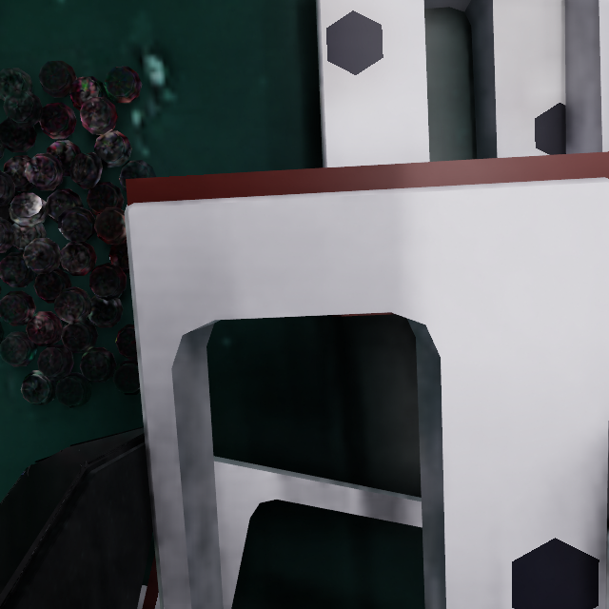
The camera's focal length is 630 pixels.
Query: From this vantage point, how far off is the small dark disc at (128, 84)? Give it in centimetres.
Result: 17.5
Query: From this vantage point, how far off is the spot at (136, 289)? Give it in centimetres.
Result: 8.7
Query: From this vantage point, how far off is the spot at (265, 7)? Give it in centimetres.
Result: 17.6
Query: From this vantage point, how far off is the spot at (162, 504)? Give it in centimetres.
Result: 9.2
